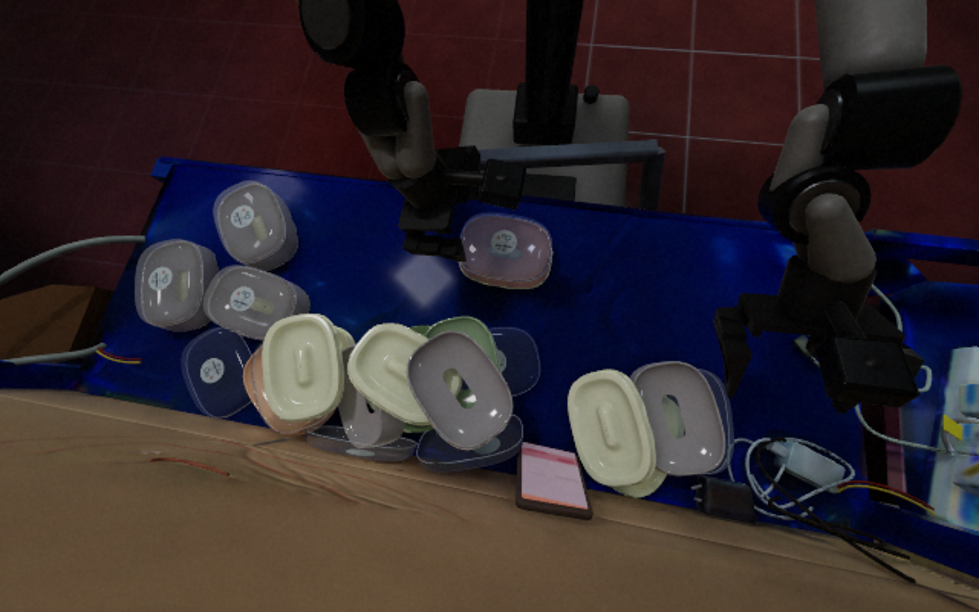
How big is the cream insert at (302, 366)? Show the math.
Real size ≈ 13.6 cm
Edge pixels: (298, 315), (307, 420)
Size in pixels = sqrt((307 - 298)^2 + (420 - 315)^2) = 105 px
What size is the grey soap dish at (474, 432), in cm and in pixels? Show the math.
Real size ≈ 13.2 cm
Edge pixels: (427, 341), (492, 438)
Size in pixels = sqrt((492 - 427)^2 + (438 - 341)^2) = 117 px
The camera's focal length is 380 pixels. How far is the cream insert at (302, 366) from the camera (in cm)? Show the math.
Distance = focal length * real size / size in pixels = 380 * 13.6 / 105 = 49.2 cm
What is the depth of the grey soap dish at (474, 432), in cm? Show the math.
Distance = focal length * real size / size in pixels = 380 * 13.2 / 117 = 42.9 cm
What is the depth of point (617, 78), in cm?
131.8
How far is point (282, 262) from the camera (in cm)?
60.2
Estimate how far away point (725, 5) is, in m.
1.355
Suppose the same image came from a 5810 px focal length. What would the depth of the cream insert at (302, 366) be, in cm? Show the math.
Distance = focal length * real size / size in pixels = 5810 * 13.6 / 105 = 752.5 cm
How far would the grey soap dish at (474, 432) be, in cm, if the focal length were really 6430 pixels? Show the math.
Distance = focal length * real size / size in pixels = 6430 * 13.2 / 117 = 725.4 cm
